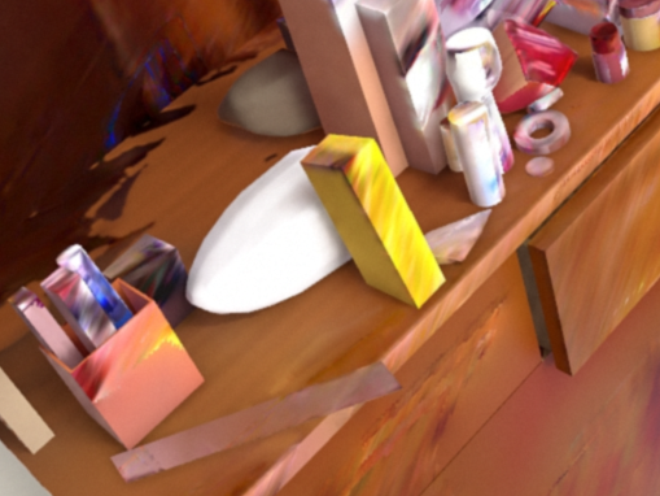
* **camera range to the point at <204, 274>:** 804 millimetres.
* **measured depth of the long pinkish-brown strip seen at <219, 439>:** 743 millimetres.
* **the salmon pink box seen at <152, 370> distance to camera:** 752 millimetres.
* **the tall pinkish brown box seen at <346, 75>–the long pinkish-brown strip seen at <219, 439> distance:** 314 millimetres.
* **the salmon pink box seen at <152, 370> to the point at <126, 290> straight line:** 66 millimetres.
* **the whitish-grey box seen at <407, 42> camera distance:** 798 millimetres.
